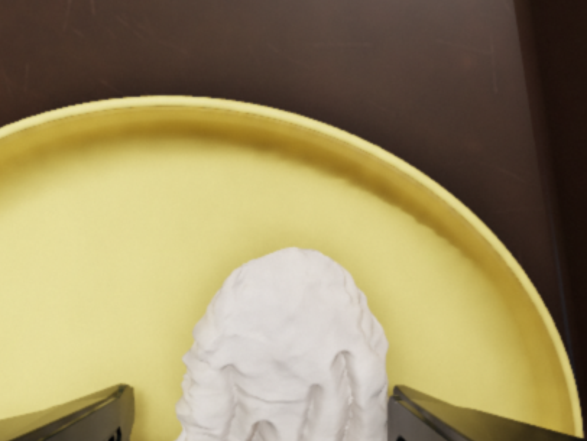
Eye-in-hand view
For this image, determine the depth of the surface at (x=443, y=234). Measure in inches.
approximately 6.5 inches
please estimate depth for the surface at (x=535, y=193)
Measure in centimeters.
approximately 16.9 centimeters
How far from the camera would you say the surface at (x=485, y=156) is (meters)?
approximately 0.167 meters
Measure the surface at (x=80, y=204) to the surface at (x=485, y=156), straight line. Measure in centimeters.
approximately 9.6 centimeters
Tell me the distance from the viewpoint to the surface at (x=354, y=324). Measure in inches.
approximately 6.4 inches
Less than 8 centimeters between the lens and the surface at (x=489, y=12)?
no
